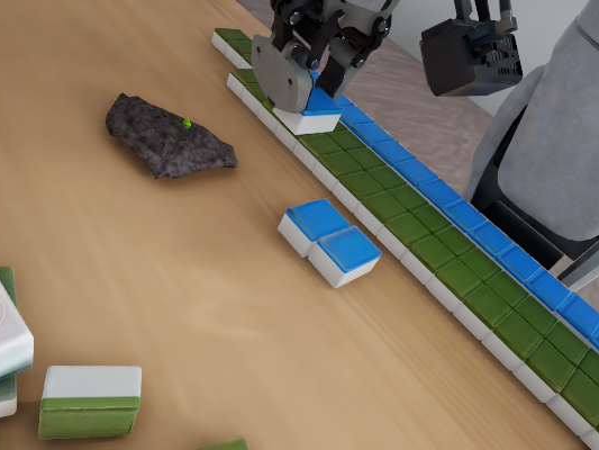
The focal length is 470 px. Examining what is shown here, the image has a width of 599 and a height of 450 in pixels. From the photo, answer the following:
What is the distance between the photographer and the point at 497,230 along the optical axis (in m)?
0.43

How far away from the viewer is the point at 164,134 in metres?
0.35

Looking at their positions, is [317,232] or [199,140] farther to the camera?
[199,140]

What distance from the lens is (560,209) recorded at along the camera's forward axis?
545 mm

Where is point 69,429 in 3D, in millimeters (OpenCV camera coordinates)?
(-95, 84, 196)

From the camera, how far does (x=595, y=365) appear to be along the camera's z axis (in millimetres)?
347

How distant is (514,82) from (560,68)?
0.915 ft

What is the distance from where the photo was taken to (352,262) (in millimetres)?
321

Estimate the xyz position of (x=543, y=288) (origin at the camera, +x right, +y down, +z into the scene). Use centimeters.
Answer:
(20.7, 5.4, 39.1)

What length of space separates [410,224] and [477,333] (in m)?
0.10

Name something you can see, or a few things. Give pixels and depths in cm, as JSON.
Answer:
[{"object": "green backed mahjong tile", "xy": [80, 390], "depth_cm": 19.0}, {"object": "blue backed tile", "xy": [323, 114], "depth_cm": 35.4}]

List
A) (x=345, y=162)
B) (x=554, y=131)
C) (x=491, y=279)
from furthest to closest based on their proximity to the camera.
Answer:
1. (x=554, y=131)
2. (x=345, y=162)
3. (x=491, y=279)

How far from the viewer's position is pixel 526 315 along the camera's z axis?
359mm

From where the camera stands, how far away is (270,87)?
0.35 metres

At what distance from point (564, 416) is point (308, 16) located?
32.2 cm

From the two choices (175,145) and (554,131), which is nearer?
(175,145)

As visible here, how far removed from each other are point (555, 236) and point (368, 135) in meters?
0.57

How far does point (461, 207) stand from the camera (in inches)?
17.33
